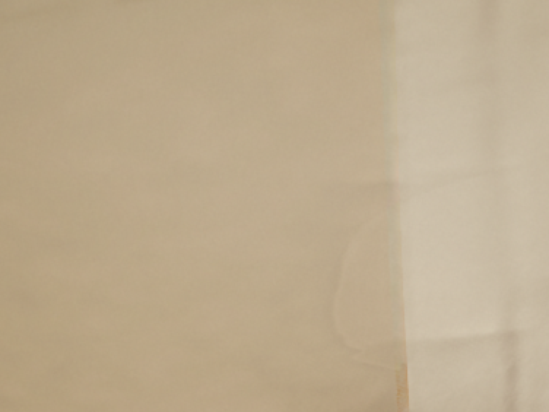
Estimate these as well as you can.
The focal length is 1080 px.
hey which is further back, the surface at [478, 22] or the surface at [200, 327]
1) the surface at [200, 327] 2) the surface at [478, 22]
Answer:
1)
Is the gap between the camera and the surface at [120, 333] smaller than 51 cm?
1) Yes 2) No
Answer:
1)
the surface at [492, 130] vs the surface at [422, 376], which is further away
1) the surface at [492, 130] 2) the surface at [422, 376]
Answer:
2)
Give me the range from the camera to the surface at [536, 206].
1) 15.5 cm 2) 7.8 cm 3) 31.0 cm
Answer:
3)
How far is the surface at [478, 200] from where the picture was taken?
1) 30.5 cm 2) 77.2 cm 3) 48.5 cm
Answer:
1)
